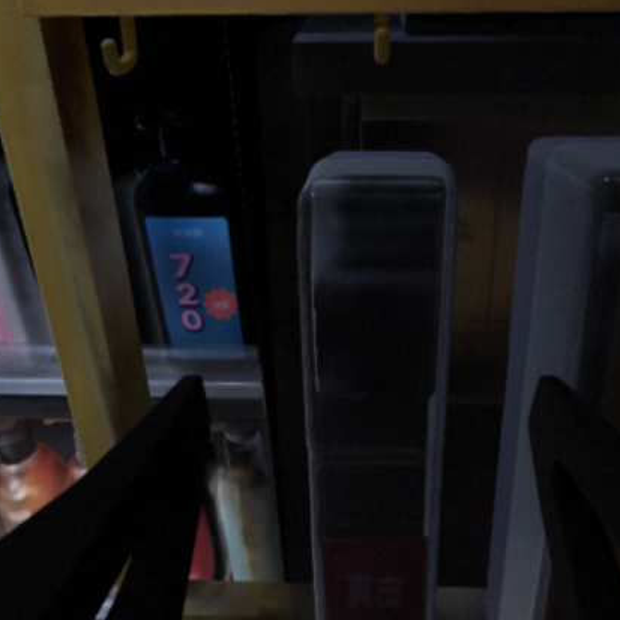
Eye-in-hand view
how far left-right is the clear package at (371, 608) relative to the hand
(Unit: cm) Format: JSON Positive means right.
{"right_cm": 0.4}
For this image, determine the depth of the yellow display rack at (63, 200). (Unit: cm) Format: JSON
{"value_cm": 22.8}
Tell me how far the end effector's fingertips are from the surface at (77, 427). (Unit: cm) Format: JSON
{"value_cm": 21.1}
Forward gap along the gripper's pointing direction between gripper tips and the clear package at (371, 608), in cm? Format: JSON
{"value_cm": 2.6}
